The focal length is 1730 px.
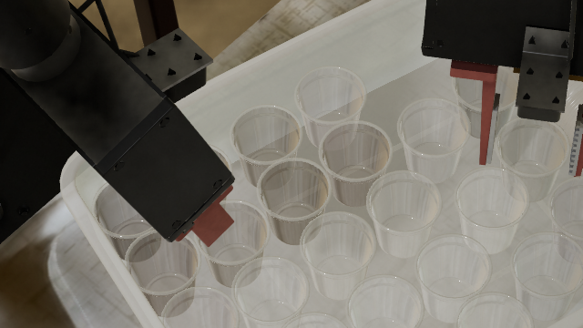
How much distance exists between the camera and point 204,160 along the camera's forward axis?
0.778 meters

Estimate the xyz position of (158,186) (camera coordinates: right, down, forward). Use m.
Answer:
(-0.059, 0.010, 0.765)

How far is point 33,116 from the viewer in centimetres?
172.5

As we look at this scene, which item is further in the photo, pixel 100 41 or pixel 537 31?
pixel 537 31

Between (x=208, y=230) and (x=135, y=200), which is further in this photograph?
(x=208, y=230)

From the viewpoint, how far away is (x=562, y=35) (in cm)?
95.2

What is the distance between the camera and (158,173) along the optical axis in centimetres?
75.8

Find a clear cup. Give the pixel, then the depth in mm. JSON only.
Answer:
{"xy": [291, 202], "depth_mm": 1062}

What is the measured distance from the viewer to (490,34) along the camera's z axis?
3.157ft

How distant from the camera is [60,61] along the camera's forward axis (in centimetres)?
74.8

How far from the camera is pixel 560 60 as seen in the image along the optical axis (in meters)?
0.959

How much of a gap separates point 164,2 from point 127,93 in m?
1.240

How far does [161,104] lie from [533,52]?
299 mm

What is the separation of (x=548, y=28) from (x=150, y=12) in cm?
106.2

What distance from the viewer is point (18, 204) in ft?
5.463

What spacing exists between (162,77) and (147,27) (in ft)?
3.872

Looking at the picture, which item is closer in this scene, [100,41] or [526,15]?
[100,41]

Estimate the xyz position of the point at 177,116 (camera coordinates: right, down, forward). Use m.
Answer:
(-0.049, -0.020, 0.738)
